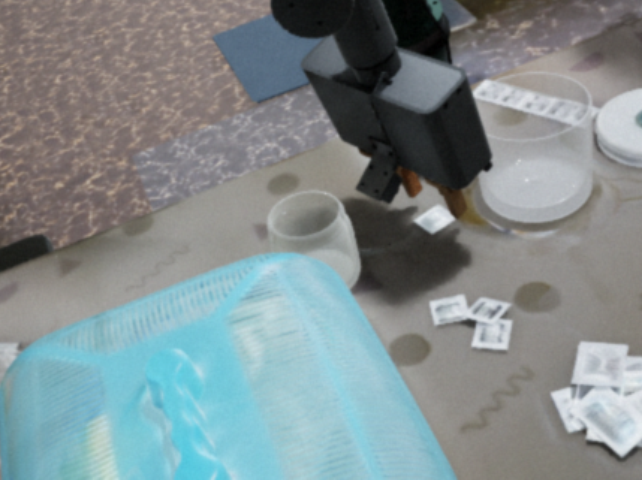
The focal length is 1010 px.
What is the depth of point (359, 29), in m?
0.710
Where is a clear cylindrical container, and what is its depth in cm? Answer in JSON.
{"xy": [530, 147], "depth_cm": 78.9}
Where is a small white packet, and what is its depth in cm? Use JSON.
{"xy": [443, 216], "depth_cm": 87.5}
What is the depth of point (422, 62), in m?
0.746
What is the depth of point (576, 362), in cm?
71.4
